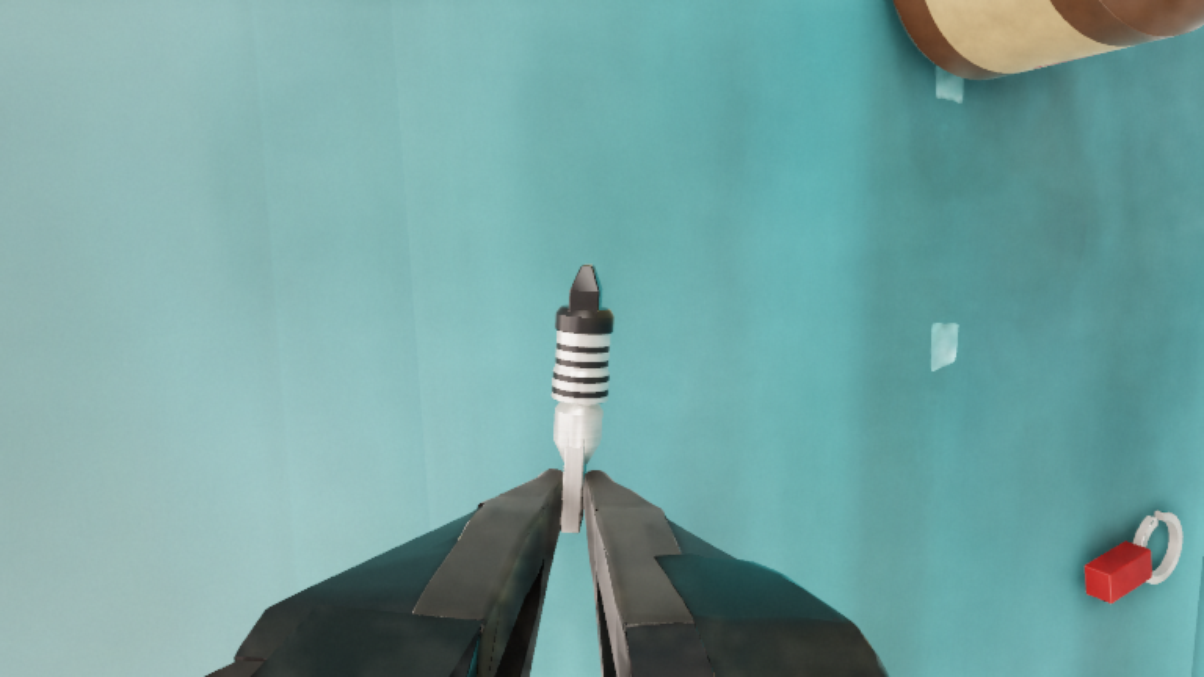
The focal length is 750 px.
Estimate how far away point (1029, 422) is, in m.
0.294
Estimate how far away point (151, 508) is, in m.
0.197
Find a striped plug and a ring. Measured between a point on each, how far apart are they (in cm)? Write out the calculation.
Striped plug: at (582, 372), depth: about 14.9 cm
Ring: at (1123, 564), depth: about 30.3 cm
Difference in the image plane: about 23.2 cm
Depth difference = 30.3 - 14.9 = 15.4 cm
Distance = sqrt(difference in the image plane^2 + depth difference^2) = sqrt(23.2^2 + 15.4^2) = 27.8 cm
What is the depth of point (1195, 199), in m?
0.307
